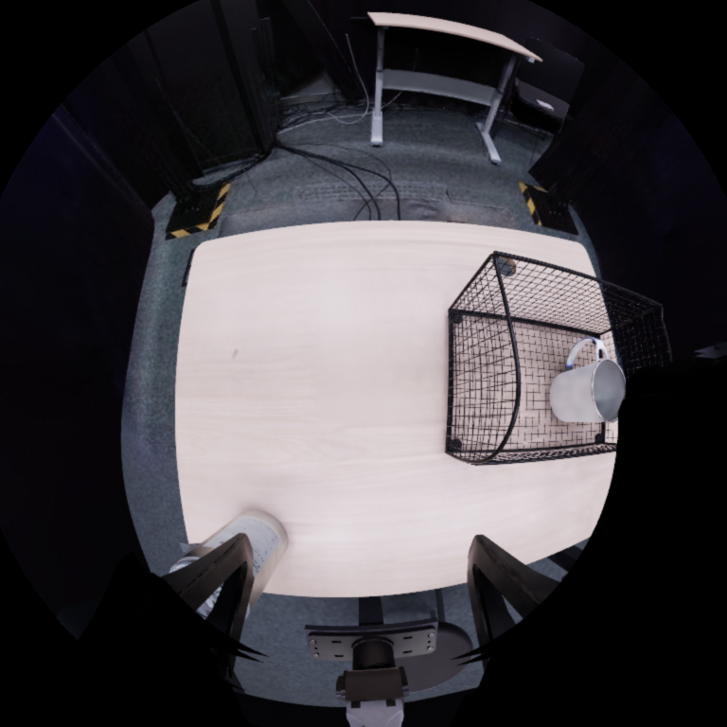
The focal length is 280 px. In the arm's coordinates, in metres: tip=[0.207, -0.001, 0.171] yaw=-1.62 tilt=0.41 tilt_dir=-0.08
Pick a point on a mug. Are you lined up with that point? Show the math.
Mug: pixel (589, 382)
Going straight down, the gripper lands at: (359, 457)
Error right in the picture ≈ 0.293 m
Error up in the picture ≈ 0.082 m
Picture right, in the arm's axes = (cos(yaw), sin(yaw)) = (cos(-1.62), sin(-1.62)) = (-0.049, -0.999)
Picture up, in the arm's axes = (-sin(yaw), cos(yaw)) = (0.999, -0.049)
Move = error right × picture right + error up × picture up = 0.293 × (-0.049, -0.999) + 0.082 × (0.999, -0.049) = (0.068, -0.297) m
Goal = tip + move = (0.207, -0.001) + (0.068, -0.297) = (0.275, -0.298) m
Distance to move = √(0.068² + (-0.297)²) = 0.305 m
Lined up (within 0.02 m)? 0.305 ≥ 0.02, so no
